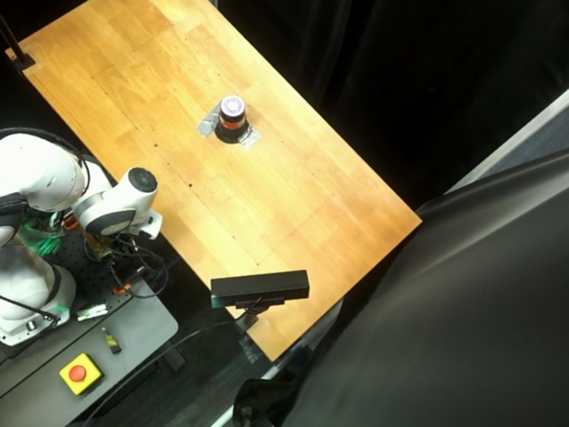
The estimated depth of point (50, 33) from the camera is 1.66 m.
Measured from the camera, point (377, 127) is 1.97 m away.
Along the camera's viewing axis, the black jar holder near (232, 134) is 1.58 m out.
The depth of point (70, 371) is 1.32 m.
